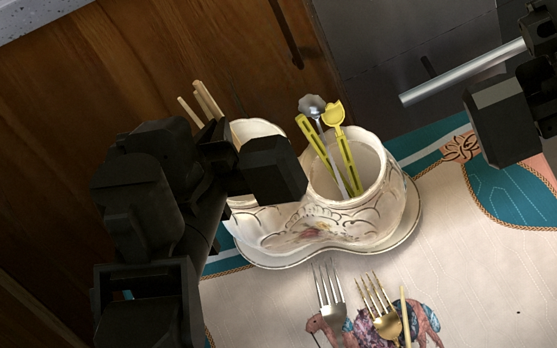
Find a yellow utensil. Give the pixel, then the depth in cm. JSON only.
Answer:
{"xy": [316, 140], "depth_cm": 107.9}

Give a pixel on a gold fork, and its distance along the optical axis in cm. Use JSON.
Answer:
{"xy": [385, 323], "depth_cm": 111.0}

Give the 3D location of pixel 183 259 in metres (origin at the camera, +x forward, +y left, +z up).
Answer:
(0.840, 0.071, -0.064)

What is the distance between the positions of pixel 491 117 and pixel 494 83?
0.025 m

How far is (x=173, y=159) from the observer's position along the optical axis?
0.907 metres

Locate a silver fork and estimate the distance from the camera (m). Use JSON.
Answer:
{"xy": [338, 309], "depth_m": 1.131}

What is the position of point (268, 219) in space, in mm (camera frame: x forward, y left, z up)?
(1070, 10, -44)

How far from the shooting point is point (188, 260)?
0.842 metres

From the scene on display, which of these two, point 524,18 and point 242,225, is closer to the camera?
point 524,18

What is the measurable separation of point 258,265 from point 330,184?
11.2 centimetres

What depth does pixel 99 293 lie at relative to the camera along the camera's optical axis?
852mm

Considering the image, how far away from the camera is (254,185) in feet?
3.076

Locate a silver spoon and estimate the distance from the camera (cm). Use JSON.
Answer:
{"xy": [308, 104], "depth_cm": 106.2}

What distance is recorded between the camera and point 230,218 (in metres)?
1.078

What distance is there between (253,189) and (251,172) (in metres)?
0.020

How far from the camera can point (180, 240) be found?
2.922 ft

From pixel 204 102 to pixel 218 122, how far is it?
0.023 metres

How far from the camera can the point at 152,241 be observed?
845 mm

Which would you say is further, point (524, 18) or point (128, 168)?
point (128, 168)

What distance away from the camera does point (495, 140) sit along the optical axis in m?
0.792
